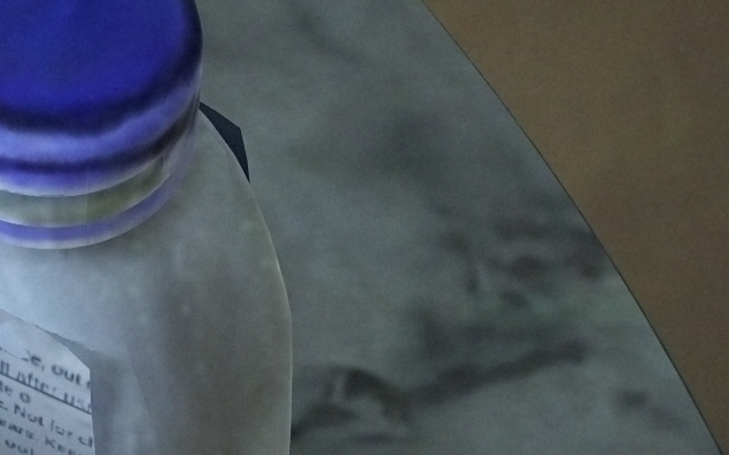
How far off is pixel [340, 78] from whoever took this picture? 72.9 cm.
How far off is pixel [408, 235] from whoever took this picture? 70.7 cm.
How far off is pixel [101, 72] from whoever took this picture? 54.2 cm.
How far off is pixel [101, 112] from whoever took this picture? 53.8 cm.
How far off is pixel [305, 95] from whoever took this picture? 72.6 cm.
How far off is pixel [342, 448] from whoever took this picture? 67.7 cm.
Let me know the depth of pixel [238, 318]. 56.4 cm.
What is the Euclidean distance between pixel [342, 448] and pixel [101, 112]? 15.0 cm.
